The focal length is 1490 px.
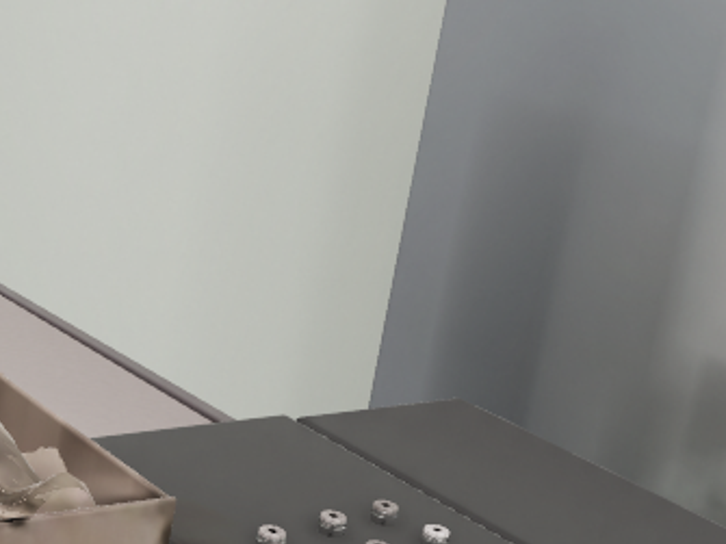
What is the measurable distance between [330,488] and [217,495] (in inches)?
2.71

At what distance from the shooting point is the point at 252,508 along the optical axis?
76.4 cm

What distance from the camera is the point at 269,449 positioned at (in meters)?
0.850

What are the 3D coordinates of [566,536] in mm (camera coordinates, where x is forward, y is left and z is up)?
(818, -110, -143)

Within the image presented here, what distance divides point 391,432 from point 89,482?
10.19 inches

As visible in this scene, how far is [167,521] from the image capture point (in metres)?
0.669

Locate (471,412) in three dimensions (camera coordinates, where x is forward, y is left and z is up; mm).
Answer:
(997, -72, -93)

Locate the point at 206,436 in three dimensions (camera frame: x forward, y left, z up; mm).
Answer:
(852, 89, -93)

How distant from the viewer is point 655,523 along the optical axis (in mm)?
862

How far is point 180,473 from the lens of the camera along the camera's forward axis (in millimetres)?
791

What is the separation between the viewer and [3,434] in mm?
683

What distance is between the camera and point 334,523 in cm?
74.7

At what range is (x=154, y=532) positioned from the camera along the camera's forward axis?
2.185ft

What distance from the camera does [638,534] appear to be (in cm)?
84.1
